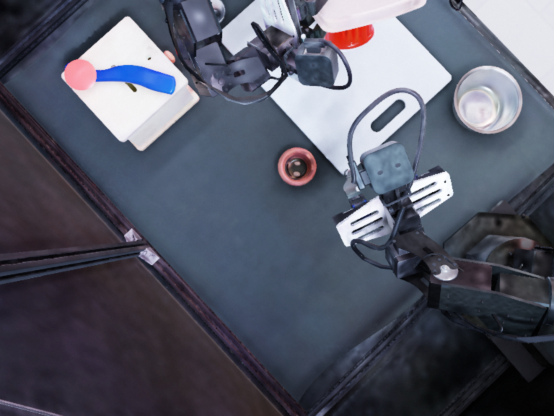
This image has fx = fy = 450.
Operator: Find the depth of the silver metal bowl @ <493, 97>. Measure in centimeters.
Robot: 82.8 centimetres
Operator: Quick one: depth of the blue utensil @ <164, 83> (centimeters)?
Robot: 72.2 centimetres
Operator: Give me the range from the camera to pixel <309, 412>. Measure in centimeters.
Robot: 80.0 centimetres
